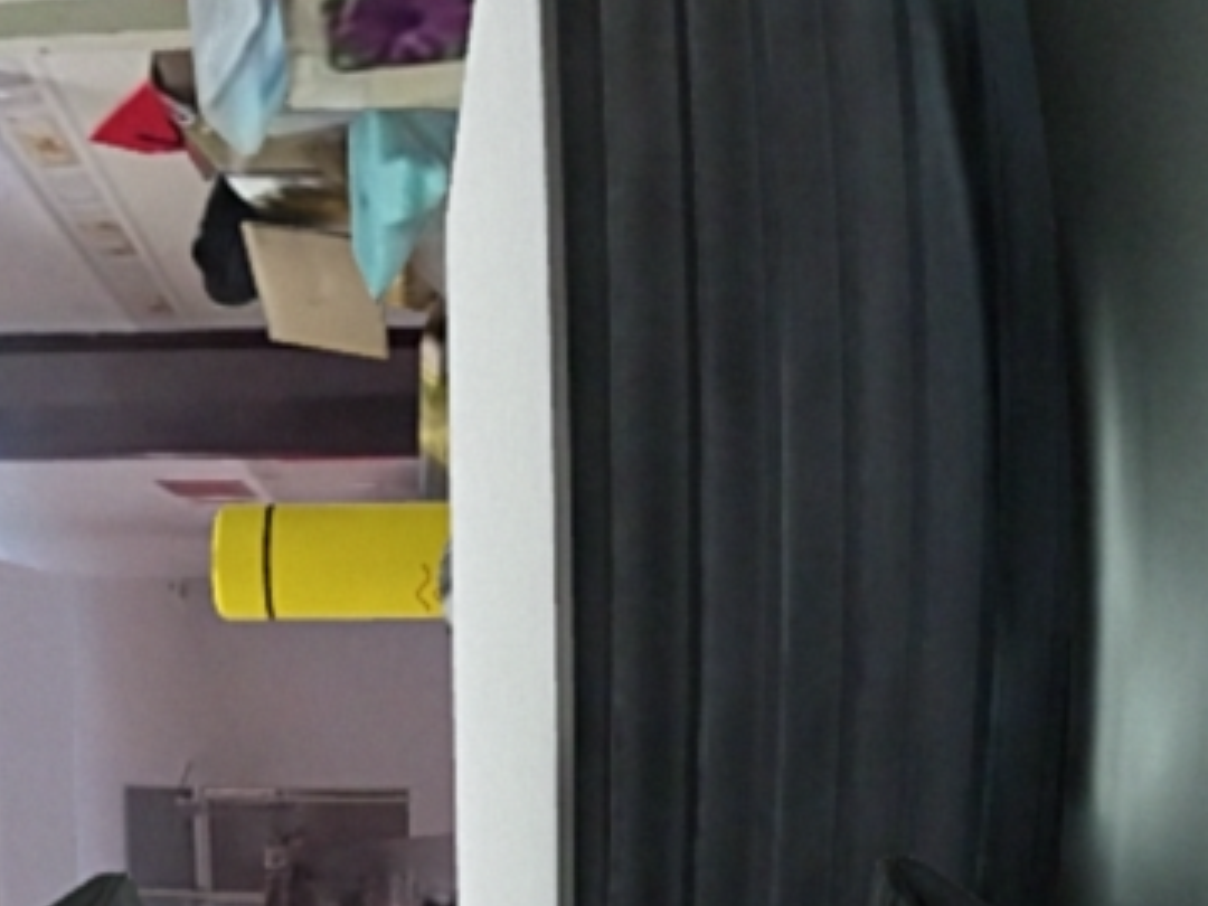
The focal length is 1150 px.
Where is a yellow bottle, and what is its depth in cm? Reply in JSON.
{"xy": [327, 572], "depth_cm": 58.4}
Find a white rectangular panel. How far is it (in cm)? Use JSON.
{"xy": [538, 293], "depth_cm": 10.4}
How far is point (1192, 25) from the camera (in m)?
0.08
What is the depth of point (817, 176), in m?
0.12
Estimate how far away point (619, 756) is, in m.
0.12
